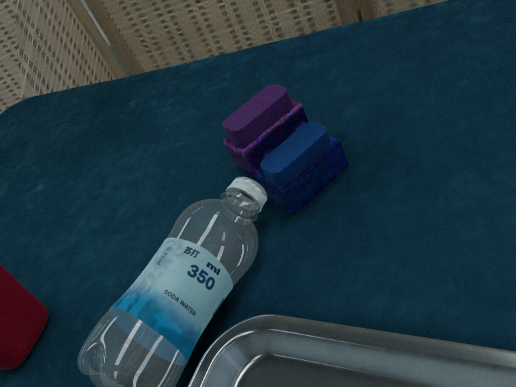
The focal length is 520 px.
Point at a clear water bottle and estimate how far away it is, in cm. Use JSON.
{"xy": [146, 354], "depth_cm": 29.3}
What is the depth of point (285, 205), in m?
0.40
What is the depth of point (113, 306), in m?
0.32
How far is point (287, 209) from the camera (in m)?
0.40
